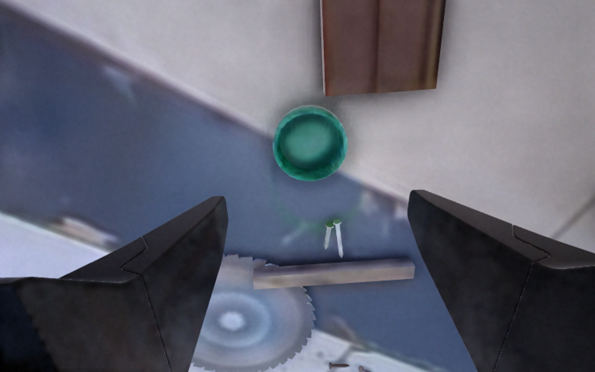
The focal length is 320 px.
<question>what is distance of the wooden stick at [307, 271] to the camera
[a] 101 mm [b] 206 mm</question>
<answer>[b]</answer>
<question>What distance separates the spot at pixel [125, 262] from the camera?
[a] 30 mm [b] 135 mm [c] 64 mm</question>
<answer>[c]</answer>
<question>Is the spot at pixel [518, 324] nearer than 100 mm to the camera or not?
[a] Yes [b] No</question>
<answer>[a]</answer>
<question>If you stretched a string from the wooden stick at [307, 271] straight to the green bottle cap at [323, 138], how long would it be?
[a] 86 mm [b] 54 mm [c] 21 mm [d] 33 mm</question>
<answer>[a]</answer>
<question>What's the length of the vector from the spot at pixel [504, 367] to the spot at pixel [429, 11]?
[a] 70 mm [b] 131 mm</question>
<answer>[b]</answer>
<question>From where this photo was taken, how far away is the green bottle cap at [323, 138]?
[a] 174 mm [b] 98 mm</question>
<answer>[a]</answer>
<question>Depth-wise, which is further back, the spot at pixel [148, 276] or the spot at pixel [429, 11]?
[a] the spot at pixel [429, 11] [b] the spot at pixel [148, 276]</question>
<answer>[a]</answer>
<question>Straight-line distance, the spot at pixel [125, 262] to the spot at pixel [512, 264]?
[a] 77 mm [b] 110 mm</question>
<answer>[a]</answer>
